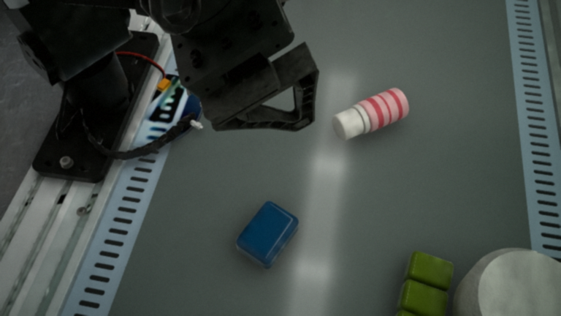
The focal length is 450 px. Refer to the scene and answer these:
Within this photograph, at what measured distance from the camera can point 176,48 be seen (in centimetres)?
25.2

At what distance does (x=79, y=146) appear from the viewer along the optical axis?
44.4cm

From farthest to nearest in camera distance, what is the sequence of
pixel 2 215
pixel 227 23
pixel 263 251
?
pixel 2 215, pixel 263 251, pixel 227 23

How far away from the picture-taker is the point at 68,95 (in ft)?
1.438

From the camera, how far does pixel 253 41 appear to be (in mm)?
226

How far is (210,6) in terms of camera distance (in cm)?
22.5

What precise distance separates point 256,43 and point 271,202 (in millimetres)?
193

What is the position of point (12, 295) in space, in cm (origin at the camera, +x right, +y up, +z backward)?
(-23.0, -11.8, -38.4)

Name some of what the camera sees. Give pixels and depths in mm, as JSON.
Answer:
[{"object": "striped bottle", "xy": [382, 107], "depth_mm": 431}]

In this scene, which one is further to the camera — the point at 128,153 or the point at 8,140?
the point at 8,140

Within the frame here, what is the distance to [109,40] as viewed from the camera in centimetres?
38.0

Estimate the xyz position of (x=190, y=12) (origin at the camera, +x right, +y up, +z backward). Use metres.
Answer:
(-0.038, 0.060, -0.186)

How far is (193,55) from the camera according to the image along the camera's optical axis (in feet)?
0.782

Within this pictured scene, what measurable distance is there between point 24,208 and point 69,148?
0.227 ft

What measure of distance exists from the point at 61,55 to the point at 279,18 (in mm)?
218

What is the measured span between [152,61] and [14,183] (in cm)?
18.7

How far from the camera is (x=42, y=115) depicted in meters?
0.483

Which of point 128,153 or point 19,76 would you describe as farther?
point 19,76
